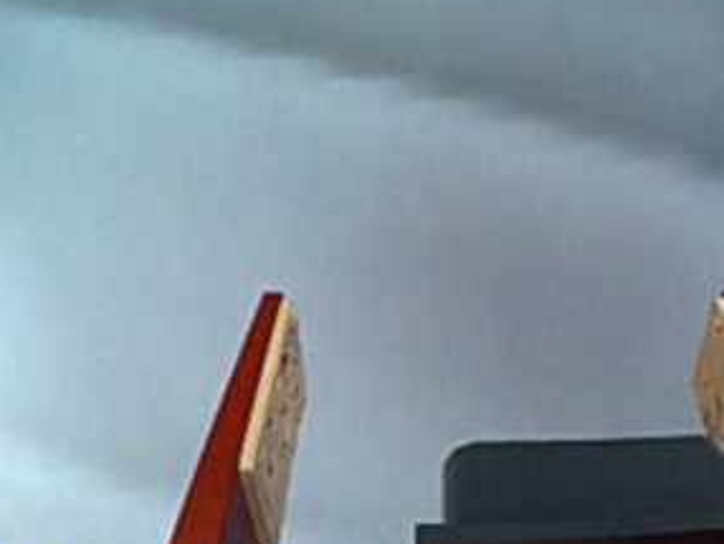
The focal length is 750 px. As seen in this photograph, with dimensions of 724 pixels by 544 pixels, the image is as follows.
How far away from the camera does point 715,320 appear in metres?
0.124

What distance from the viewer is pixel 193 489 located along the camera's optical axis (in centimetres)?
9.8

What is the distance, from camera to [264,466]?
0.351ft

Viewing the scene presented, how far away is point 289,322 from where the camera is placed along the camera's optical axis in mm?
129

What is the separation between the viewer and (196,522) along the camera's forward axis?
3.67 inches

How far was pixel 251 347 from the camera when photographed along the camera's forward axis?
121mm

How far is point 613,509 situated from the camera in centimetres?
4.5

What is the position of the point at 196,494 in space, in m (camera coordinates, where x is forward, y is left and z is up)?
(0.097, 0.023, -0.030)

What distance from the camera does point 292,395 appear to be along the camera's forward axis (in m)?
0.127

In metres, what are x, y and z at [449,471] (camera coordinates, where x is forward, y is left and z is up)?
(0.055, -0.006, -0.015)

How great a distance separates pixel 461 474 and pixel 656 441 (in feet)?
0.053

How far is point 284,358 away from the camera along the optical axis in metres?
0.123

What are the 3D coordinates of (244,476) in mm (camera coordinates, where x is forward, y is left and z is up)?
(103, 17, -29)
